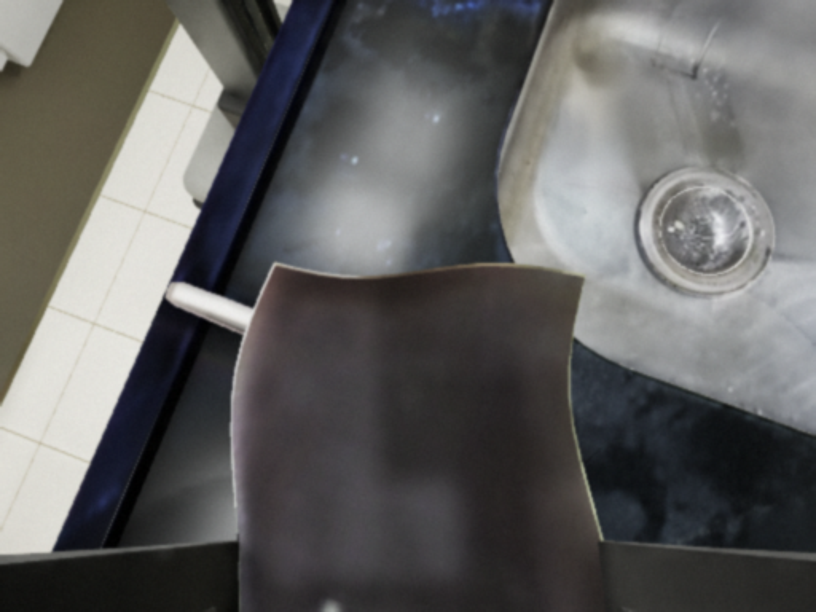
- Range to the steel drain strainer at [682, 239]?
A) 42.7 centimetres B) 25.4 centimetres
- A
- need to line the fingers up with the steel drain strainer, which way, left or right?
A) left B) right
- B
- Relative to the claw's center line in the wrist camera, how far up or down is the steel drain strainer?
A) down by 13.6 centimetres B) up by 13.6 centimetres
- B
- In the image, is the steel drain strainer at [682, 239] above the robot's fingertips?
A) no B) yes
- B
